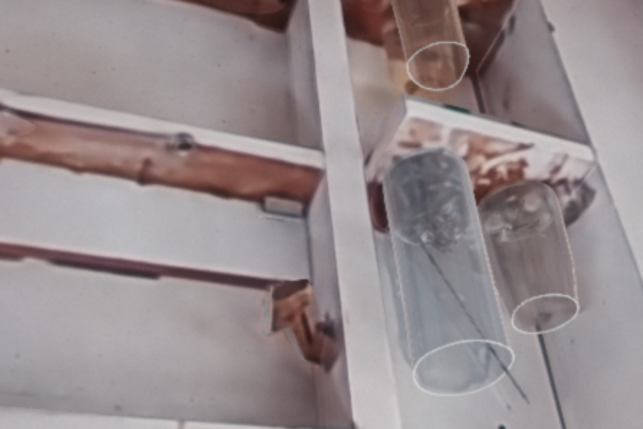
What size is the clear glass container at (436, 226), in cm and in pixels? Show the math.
True size ~ 21.8 cm
Edge pixels: (408, 151), (472, 392)
Apparent size = sqrt((472 - 408)**2 + (392 - 151)**2) = 249 px
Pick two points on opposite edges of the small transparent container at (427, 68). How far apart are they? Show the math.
True size ~ 6.5 cm
Edge pixels: (399, 36), (460, 22)
Apparent size = sqrt((460 - 399)**2 + (36 - 22)**2) = 63 px
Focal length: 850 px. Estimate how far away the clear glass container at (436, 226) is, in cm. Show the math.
Depth = focal length * true size / apparent size = 850 * 21.8 / 249 = 74.4 cm
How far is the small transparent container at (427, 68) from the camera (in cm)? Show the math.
Depth = focal length * true size / apparent size = 850 * 6.5 / 63 = 87.7 cm
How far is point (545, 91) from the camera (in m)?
0.911
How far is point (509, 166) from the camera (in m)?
0.788
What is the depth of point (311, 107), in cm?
83.5
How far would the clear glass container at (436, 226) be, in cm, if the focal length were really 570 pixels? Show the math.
Depth = focal length * true size / apparent size = 570 * 21.8 / 249 = 49.9 cm
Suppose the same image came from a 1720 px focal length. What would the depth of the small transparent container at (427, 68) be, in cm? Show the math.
Depth = focal length * true size / apparent size = 1720 * 6.5 / 63 = 177.5 cm
